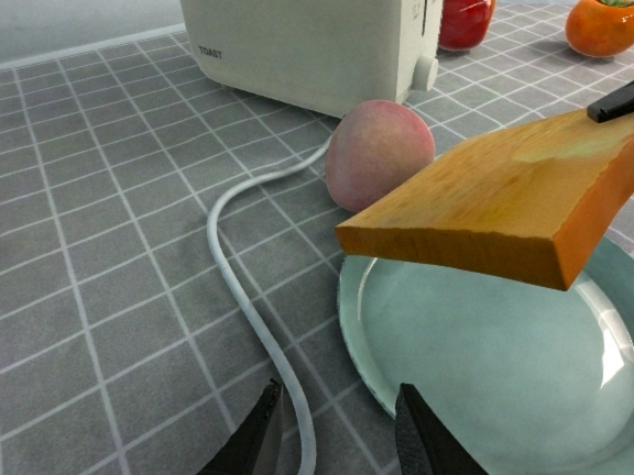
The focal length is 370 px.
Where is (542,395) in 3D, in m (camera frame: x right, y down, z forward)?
(0.115, 0.080, 0.183)

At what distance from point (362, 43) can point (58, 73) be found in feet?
1.285

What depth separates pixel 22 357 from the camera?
216mm

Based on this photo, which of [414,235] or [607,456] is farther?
[607,456]

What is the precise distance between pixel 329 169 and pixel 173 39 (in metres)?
0.412

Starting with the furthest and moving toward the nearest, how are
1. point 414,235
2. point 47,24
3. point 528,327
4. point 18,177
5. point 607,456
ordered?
point 47,24 → point 18,177 → point 528,327 → point 607,456 → point 414,235

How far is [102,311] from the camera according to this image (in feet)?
0.765

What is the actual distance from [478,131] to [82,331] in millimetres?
355

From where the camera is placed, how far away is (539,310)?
0.216 m

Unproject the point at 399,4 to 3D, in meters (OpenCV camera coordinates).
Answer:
(0.059, -0.165, 0.261)

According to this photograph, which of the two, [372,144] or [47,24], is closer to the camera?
[372,144]

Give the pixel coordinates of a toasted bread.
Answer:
(557, 184)

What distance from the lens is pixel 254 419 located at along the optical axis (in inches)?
4.35

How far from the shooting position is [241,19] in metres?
0.323

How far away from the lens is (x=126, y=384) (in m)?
0.202

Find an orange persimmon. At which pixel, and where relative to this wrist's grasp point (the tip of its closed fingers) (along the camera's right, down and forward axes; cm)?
(608, 37), offset (33.5, -29.5, 28.9)

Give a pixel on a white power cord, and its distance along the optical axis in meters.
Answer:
(282, 366), 0.187 meters

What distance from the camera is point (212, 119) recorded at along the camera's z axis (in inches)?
14.96

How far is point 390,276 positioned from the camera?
23.8cm

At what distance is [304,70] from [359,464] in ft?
0.962
